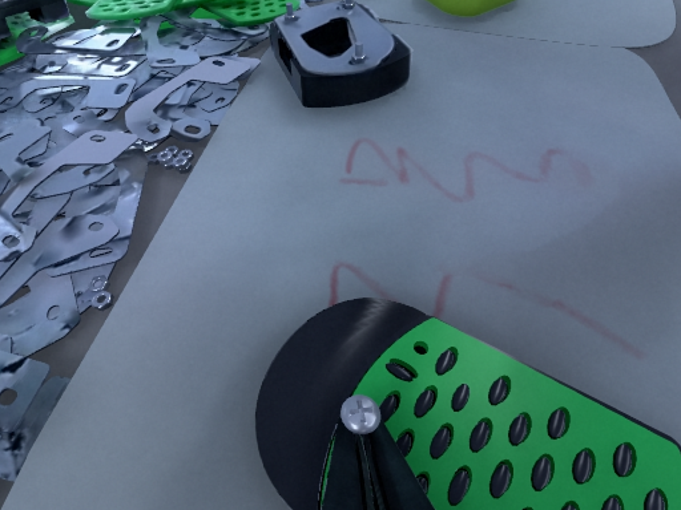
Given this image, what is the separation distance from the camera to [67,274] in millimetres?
159

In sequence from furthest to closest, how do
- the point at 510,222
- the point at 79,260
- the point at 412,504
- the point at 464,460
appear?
the point at 510,222 → the point at 79,260 → the point at 464,460 → the point at 412,504

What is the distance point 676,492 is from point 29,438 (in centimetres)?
17.5

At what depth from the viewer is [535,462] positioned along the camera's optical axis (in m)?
0.109

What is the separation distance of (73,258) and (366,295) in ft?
0.385

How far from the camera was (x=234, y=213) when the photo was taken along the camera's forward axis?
0.187 m

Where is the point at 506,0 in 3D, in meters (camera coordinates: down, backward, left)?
(-0.178, -0.298, -0.115)

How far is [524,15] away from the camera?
0.977ft

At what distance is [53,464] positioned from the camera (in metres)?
0.123

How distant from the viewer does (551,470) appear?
0.110 metres

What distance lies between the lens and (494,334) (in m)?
0.152

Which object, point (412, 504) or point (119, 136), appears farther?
point (119, 136)

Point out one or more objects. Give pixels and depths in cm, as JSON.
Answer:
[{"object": "silver screw", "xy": [366, 417], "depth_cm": 8.5}, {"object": "metal bracket", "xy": [177, 118], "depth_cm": 22.1}]

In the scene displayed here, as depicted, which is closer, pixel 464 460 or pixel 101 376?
pixel 464 460

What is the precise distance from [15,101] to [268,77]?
15.0 cm

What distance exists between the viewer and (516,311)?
15.7cm

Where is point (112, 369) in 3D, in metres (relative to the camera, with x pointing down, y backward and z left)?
(0.039, -0.141, 0.078)

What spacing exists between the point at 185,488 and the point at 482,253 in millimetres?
132
